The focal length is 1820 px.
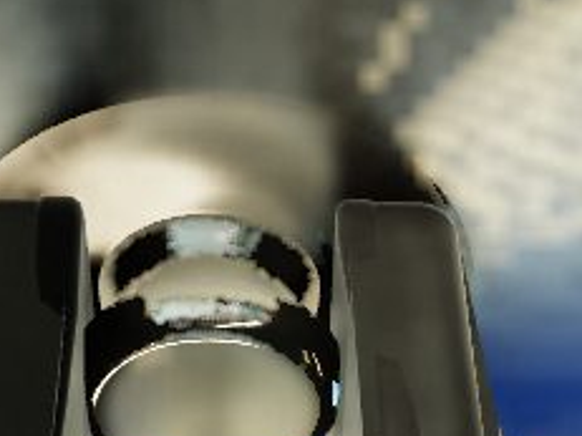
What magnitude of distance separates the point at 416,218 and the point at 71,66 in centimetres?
2.3

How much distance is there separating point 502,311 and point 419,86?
0.021 meters

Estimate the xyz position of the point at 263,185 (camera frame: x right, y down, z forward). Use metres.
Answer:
(-0.002, -0.002, 0.114)

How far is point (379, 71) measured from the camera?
10.8 cm

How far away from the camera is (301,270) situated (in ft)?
0.389

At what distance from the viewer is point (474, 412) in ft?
0.325

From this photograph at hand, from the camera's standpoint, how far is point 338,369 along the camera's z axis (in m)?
0.114

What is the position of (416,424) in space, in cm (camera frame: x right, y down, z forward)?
(0.7, 1.1, 9.7)

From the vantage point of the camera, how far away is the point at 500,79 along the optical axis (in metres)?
0.110

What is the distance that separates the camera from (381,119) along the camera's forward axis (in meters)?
0.111

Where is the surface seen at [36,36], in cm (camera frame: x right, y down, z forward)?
(-1.5, -1.1, 10.6)

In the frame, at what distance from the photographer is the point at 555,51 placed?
10.9 centimetres

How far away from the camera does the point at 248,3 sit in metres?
0.105

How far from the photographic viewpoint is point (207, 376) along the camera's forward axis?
0.367 ft
